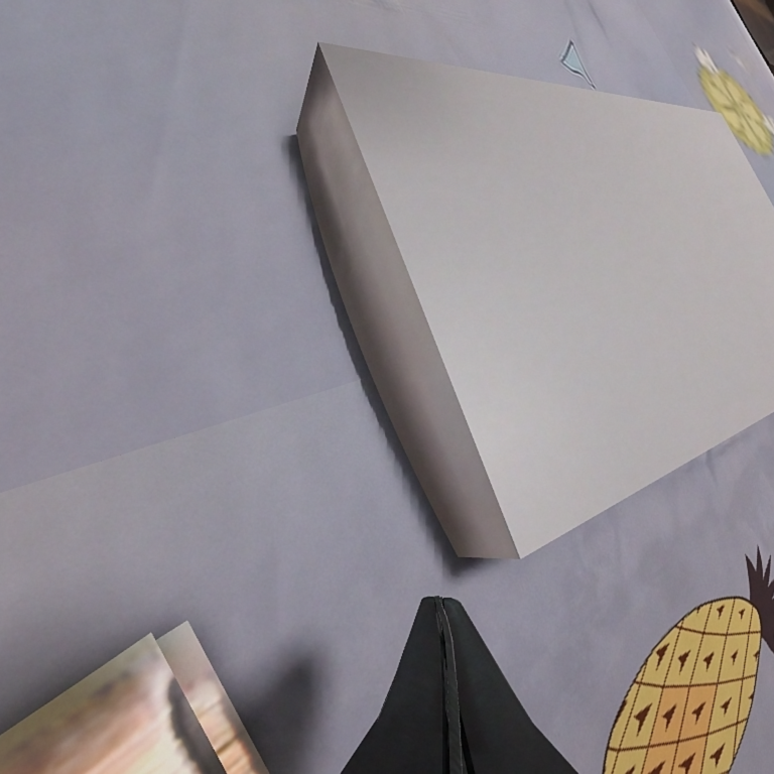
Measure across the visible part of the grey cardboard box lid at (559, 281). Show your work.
Actual size ≈ 18.6 cm
Endpoints: (437, 62), (667, 473)
Size in the image = √((667 − 437)² + (473 − 62)²) = 471 px
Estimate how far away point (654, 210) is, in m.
0.230
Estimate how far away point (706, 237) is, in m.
0.245
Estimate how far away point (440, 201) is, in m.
0.164
